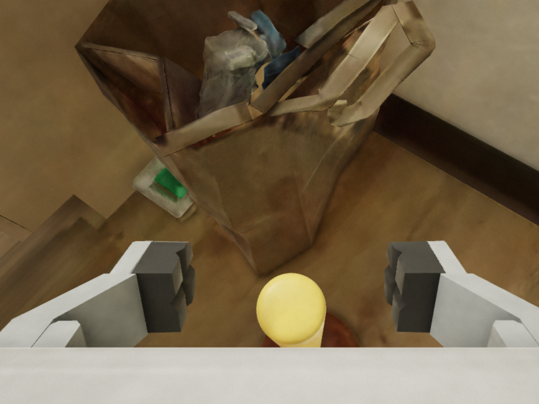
**Question:** What lateral correction lines the TCP up with the surface at [262, 56]? Answer in meters. Leave out the unit. Count right as positive.
**Answer:** -0.032

**Question:** How should I move — left/right, up/down — so the gripper aims at the surface at [429, 33]? Answer in meters. Leave out the unit. Use signs: + is right and down.
**Answer:** 0.093, -0.053

**Question:** For alignment with the surface at [176, 145], what lateral step should the arm take? Answer in meters. Leave out the unit. Use signs: + is right.
**Answer:** -0.090

**Question:** What's the forward offset of the surface at [262, 56] from the fingertips along the tool axis? Answer in meters. Leave out the unit.
**Answer:** 0.331

**Question:** Along the approach axis, how far is the surface at [176, 145] ahead of the jaws? Answer in meters. Leave out the unit.
**Answer:** 0.199

